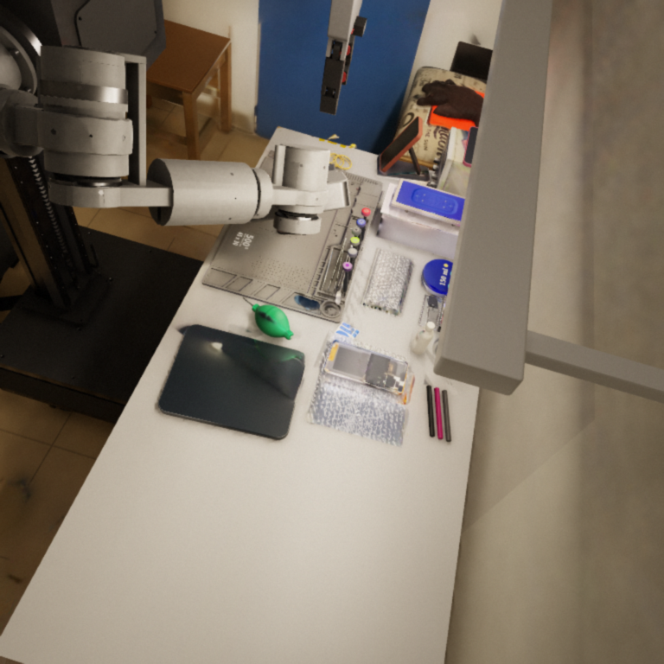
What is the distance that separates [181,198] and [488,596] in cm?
71.2

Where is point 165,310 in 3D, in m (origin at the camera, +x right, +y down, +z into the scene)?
(-0.482, -0.061, 1.690)

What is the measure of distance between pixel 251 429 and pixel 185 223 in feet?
1.61

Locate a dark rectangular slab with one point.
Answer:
(259,388)

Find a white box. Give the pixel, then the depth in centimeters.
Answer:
(402,226), 132.2 centimeters

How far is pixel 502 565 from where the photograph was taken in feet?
2.80

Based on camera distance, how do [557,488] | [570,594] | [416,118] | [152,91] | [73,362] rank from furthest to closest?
[152,91] → [73,362] → [416,118] → [557,488] → [570,594]

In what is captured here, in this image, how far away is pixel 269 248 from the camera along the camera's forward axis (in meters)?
1.30

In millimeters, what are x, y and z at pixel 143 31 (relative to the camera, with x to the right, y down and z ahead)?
(-331, -529, 1027)

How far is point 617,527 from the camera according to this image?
1.899 feet

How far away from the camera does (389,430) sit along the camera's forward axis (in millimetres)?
1095

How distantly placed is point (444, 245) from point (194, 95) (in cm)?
141.3

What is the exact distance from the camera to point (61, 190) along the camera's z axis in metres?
0.56

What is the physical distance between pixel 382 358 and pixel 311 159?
0.54 meters

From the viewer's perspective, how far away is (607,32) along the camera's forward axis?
3.702 feet

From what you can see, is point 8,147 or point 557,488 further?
point 557,488

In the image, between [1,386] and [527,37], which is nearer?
[527,37]

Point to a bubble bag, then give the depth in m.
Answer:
(375, 423), 1.100 m

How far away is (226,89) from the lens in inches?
102.75

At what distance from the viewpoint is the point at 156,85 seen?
2255 mm
